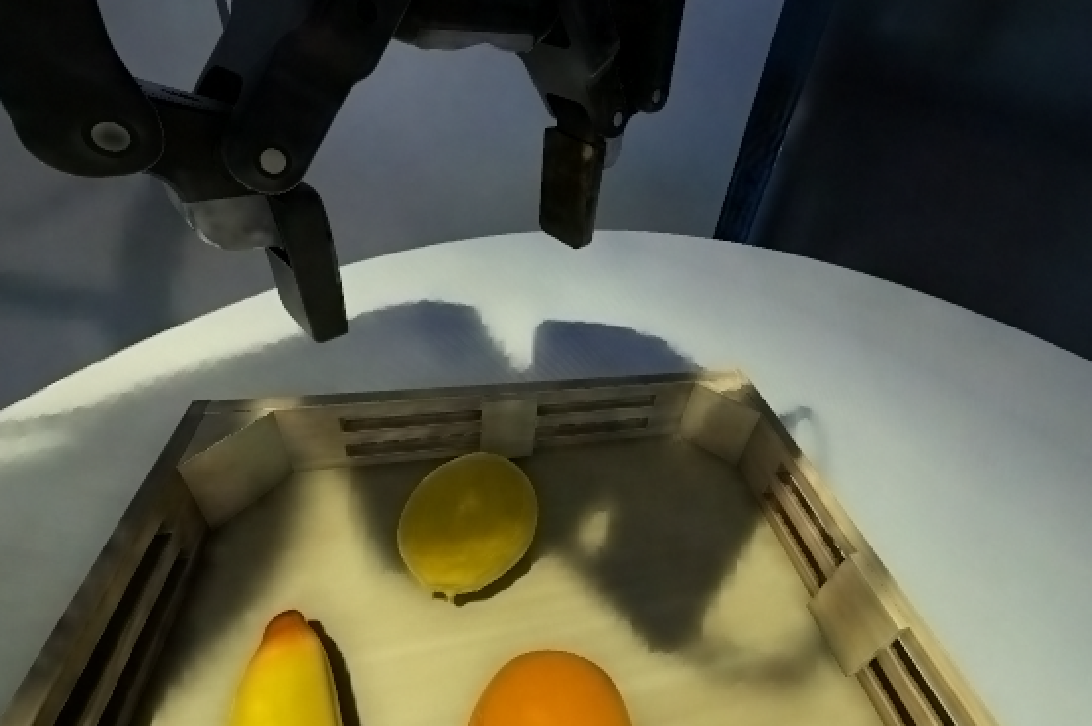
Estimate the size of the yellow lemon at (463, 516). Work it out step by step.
True size: about 5.3 cm
Edges: (431, 473), (505, 572)
Apparent size = sqrt((505 - 431)^2 + (572 - 473)^2) = 124 px
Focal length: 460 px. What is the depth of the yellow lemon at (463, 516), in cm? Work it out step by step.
Distance from the camera = focal length * true size / apparent size = 460 * 5.3 / 124 = 19.7 cm
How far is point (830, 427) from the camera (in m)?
0.349
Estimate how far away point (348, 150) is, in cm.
85.8
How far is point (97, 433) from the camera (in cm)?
25.5
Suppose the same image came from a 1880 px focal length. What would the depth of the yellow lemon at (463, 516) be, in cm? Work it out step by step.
Distance from the camera = focal length * true size / apparent size = 1880 * 5.3 / 124 = 80.4 cm
